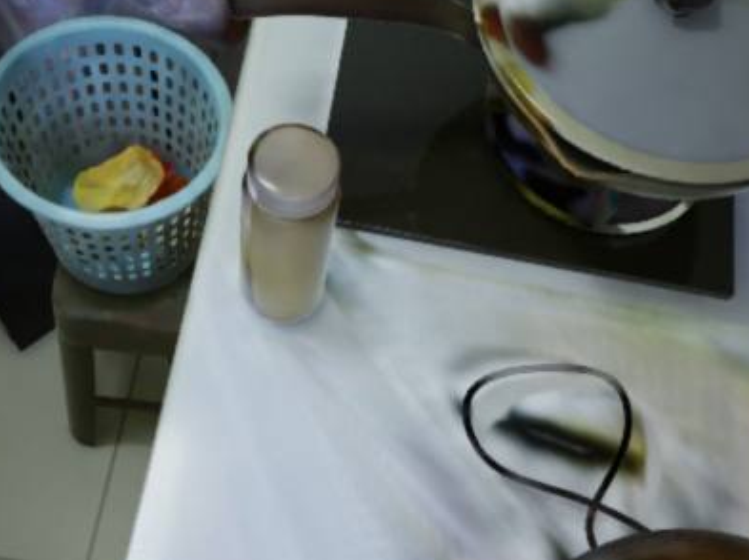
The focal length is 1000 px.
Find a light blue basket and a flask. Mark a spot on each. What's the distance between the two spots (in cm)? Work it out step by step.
Light blue basket: pixel (48, 208), depth ~ 107.8 cm
Flask: pixel (286, 282), depth ~ 80.3 cm
Difference in the image plane ~ 29.9 cm
Depth difference = 107.8 - 80.3 = 27.5 cm
Total distance = sqrt(difference in the image plane**2 + depth difference**2) = sqrt(29.9**2 + 27.5**2) = 40.6 cm
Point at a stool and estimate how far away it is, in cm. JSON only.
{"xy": [103, 313], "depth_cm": 132.0}
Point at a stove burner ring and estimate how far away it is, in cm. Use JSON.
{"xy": [553, 189], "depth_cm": 94.3}
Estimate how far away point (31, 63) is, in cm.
117.0
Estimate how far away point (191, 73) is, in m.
1.200
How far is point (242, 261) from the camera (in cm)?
81.7
